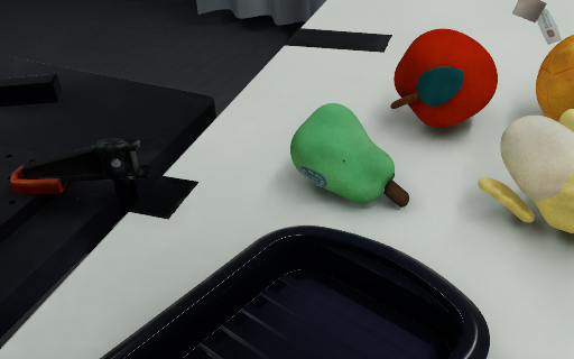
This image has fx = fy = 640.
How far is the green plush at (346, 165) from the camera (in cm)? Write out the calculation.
Real span ≈ 7.8 cm
Endpoints: (307, 119), (374, 199)
Apparent span = √((374 - 307)² + (199 - 119)²) = 104 px
Distance from the camera = focal length × real span / apparent span = 640 × 7.8 / 104 = 48.0 cm
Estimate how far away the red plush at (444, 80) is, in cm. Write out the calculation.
Real span ≈ 7.9 cm
Endpoints: (424, 124), (466, 35)
Apparent span = √((466 - 424)² + (124 - 35)²) = 98 px
Distance from the camera = focal length × real span / apparent span = 640 × 7.9 / 98 = 51.6 cm
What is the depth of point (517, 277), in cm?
40.1
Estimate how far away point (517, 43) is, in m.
0.692
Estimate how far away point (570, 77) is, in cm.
49.3
